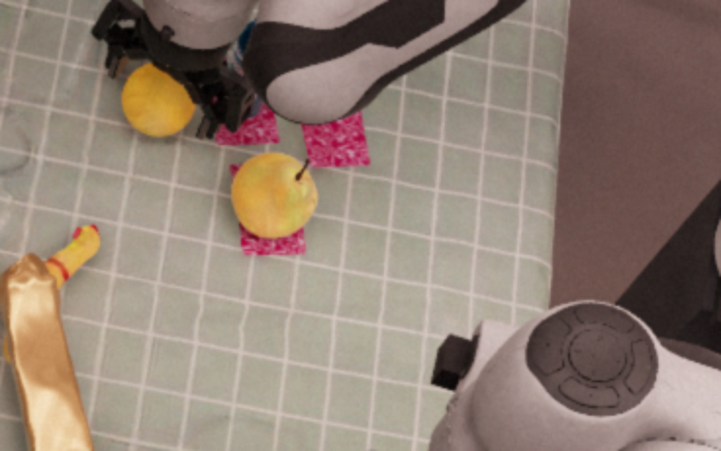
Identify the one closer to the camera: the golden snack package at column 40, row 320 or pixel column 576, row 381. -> pixel column 576, row 381
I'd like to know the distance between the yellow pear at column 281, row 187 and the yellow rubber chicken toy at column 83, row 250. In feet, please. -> 0.6 ft
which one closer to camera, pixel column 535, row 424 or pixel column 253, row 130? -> pixel column 535, row 424
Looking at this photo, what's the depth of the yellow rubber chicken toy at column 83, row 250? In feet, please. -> 6.2 ft
